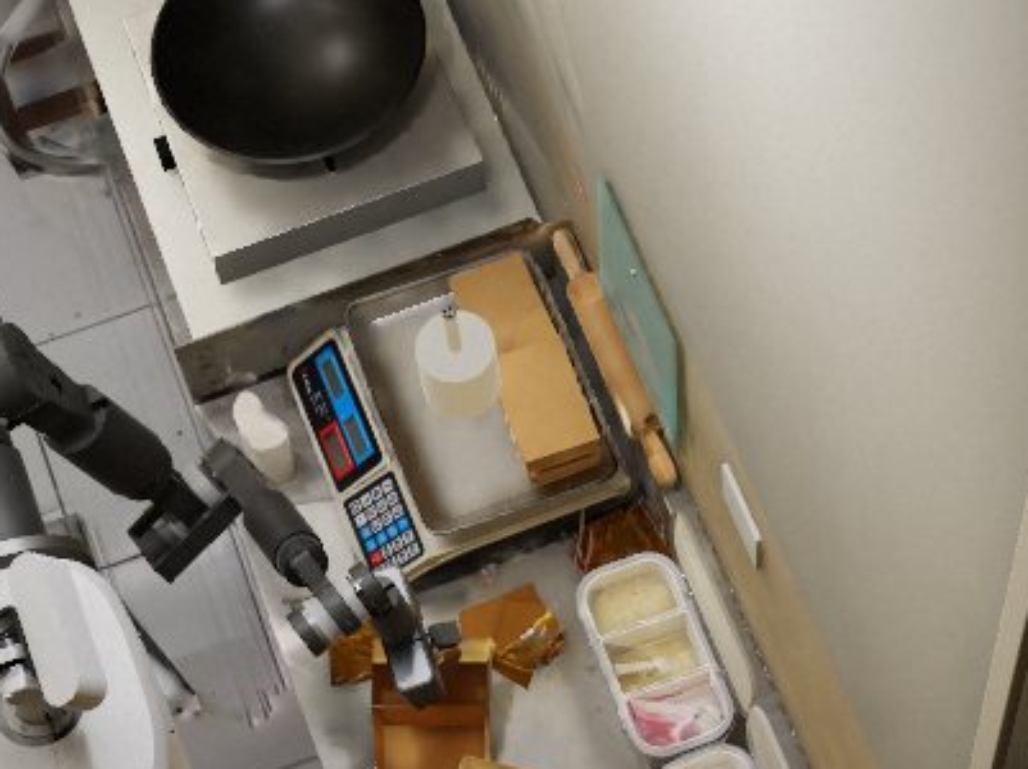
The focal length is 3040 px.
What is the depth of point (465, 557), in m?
3.725
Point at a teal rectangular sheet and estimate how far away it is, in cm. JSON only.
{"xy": [626, 288], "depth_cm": 346.4}
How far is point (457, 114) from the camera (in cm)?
403.0
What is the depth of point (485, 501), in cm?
365.3
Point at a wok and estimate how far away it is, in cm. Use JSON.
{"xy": [308, 6], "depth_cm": 407.2}
